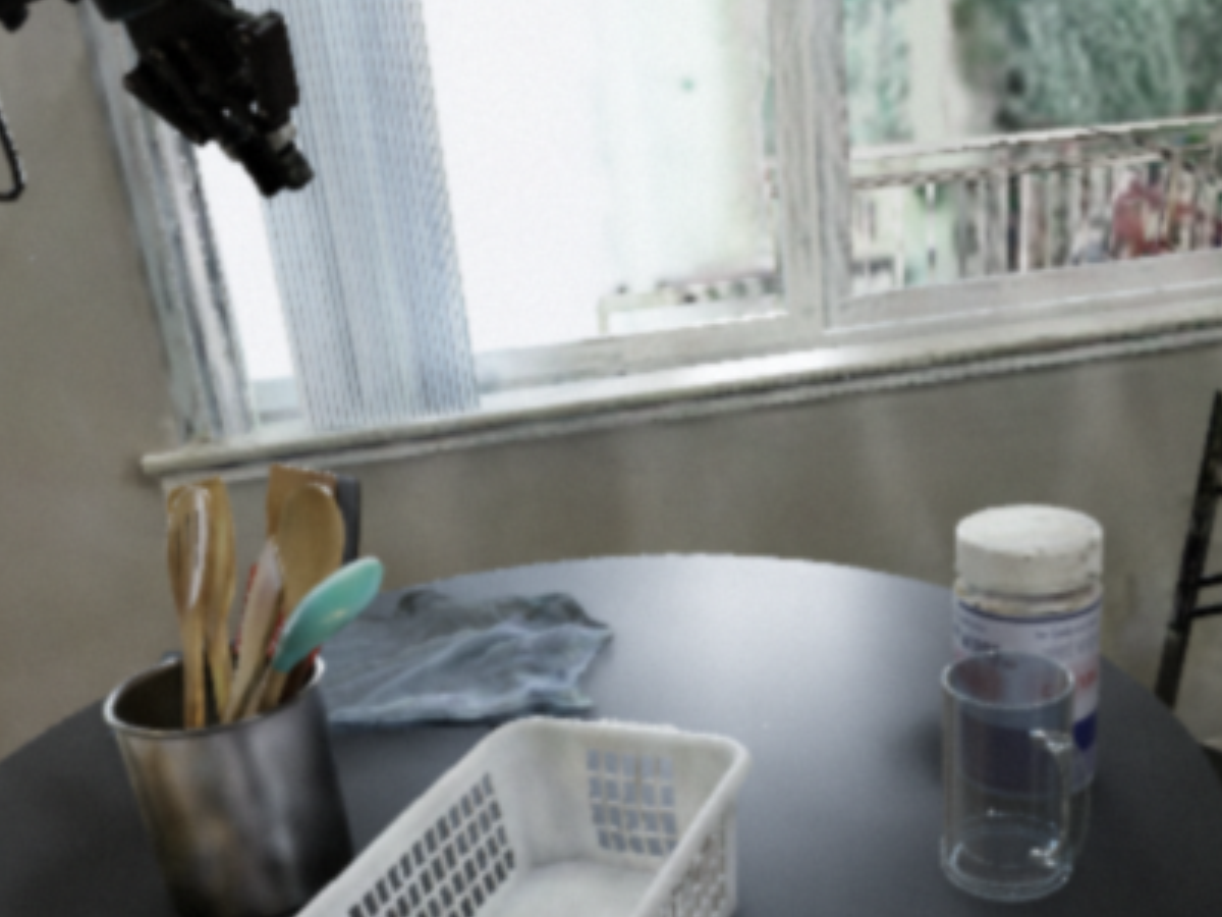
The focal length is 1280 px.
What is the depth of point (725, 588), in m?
1.44
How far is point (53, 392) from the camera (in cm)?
156.8
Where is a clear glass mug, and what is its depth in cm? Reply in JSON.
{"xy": [1034, 808], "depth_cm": 85.3}
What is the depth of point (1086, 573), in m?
0.93
